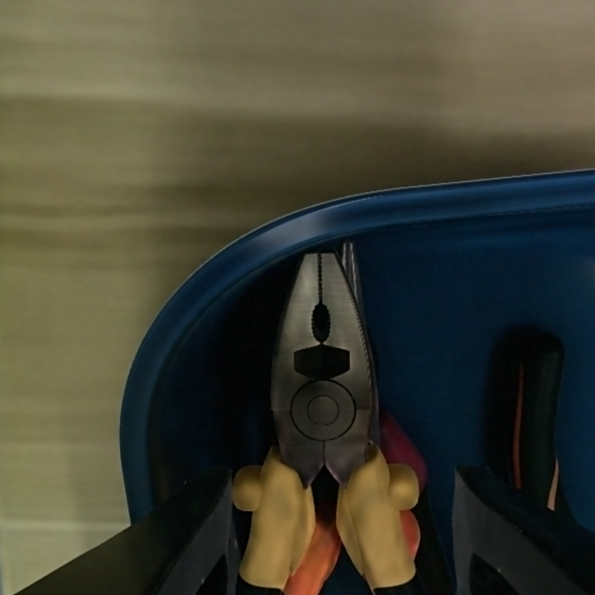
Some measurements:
> Please tell me the depth of the point at (329, 392) as seen from the camera. Use mm. Tell me briefly.
It's roughly 144 mm from the lens.
> How far would I have to move to get from the point at (459, 589) to the point at (370, 31) in a straight line? Use mm. Tell me briefly.
roughly 128 mm
> Depth reading at the point at (469, 540)? Use mm. Tell me briefly.
Roughly 91 mm from the viewpoint.
> distance from camera to the point at (459, 589)? Use mm. Tell me briefly.
Somewhere near 96 mm.
> how far away is the point at (337, 36) from the camera in this shot
Use mm. Tell me briefly.
Roughly 161 mm from the viewpoint.
